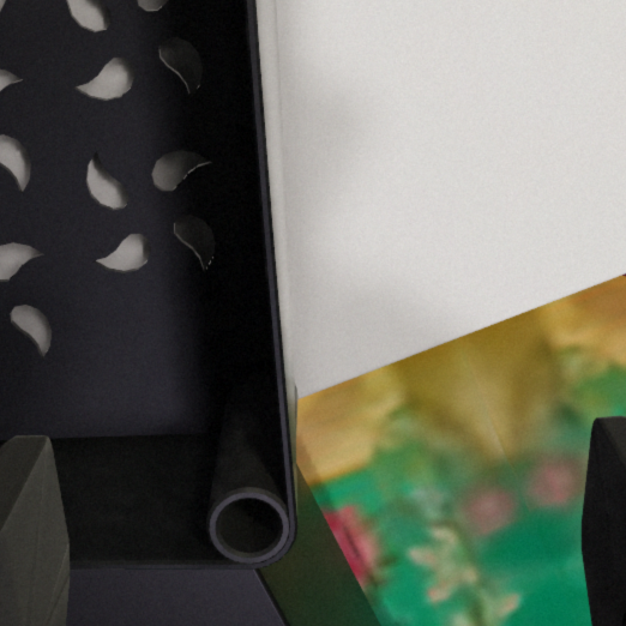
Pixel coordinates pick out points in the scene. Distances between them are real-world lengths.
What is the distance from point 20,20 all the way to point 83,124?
0.021 metres

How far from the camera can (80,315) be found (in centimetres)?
26.7

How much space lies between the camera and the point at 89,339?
26.9 centimetres

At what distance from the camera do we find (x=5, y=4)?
0.244m

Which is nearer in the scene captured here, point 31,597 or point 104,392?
point 31,597

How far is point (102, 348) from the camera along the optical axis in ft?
0.886

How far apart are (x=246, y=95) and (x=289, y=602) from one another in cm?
64.0

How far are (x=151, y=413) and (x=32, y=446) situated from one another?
0.560 feet

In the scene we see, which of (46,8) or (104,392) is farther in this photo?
(104,392)

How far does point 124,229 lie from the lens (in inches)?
10.26

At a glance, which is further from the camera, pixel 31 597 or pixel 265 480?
pixel 265 480

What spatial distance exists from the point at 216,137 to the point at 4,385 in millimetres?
65

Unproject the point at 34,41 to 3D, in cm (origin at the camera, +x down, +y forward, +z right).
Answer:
(-4.9, 24.7, -5.0)

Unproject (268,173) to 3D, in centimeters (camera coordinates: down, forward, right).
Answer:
(-2.1, 21.1, -0.7)

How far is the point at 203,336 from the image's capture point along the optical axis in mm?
269

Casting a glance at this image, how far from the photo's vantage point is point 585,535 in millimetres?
114

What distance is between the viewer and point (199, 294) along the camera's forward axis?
26.6 cm
